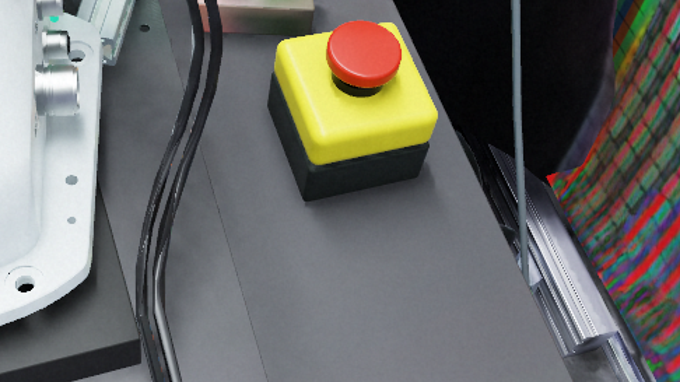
Is the separation between the point at (252, 9) and the camera under 40 inches? Yes or no?
Yes

Is the separation between the point at (440, 23) and the camera under 40 inches? Yes or no?
No

Is the separation between the point at (232, 302) and the camera under 16 inches? Yes or no?
No

Is the separation between the point at (193, 246) and the camera under 10 inches? Yes or no?
No

Is the separation between the point at (108, 167) and the camera under 10 inches? Yes or no?
No

Is the separation between the point at (154, 165) and the camera under 40 inches? Yes or no?
Yes

What's the depth of the point at (565, 112) in this frame in inches?
About 53.4 inches

